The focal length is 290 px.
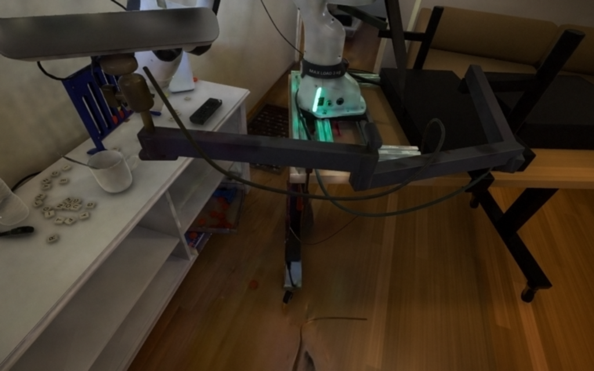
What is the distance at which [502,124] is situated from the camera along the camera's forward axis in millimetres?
426

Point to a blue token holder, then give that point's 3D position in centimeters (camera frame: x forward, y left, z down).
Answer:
(77, 93), at (77.1, 58.9, -24.6)

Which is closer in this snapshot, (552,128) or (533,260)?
(552,128)

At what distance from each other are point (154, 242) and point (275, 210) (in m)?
0.686

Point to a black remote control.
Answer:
[203, 110]

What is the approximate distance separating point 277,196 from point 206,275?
1.924 ft

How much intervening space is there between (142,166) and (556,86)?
1.425 metres

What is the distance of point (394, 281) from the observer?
4.397 ft

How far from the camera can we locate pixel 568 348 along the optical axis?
1.176 metres

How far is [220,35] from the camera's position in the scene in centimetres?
163.5

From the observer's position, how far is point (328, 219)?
1577 millimetres

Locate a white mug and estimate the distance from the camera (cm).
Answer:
[114, 173], 74.8 cm

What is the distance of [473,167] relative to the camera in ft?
1.205

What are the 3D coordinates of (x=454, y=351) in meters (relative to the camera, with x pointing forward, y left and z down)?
(1.140, -0.624, 0.659)

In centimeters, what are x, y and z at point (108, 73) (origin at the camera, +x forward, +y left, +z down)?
(25.3, 16.6, -9.9)

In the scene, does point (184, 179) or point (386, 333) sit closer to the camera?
point (386, 333)

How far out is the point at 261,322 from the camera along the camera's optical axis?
1172 mm

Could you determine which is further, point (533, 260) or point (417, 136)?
point (533, 260)

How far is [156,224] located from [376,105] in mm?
903

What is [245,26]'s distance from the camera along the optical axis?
6.149 ft
